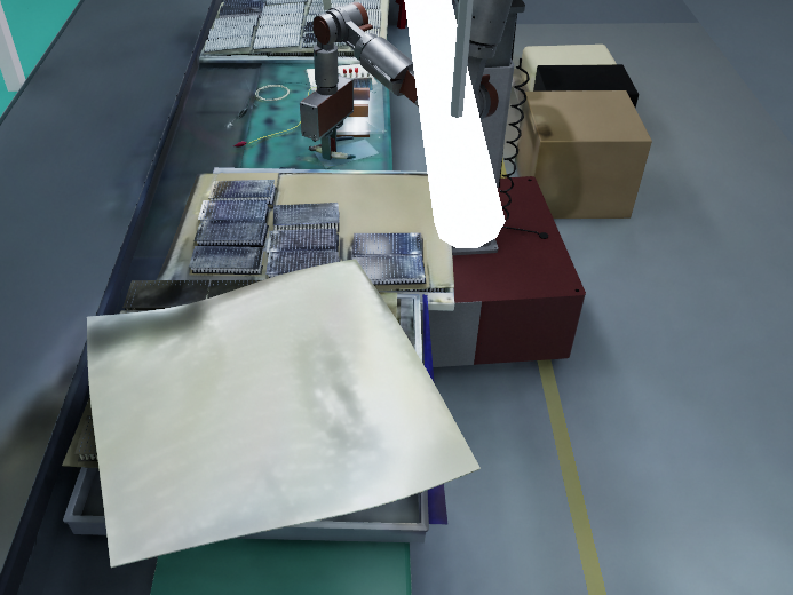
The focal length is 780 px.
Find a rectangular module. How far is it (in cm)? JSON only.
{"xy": [319, 213], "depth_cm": 160.3}
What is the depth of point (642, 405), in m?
2.231
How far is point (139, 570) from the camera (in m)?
1.101
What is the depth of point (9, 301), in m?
1.464
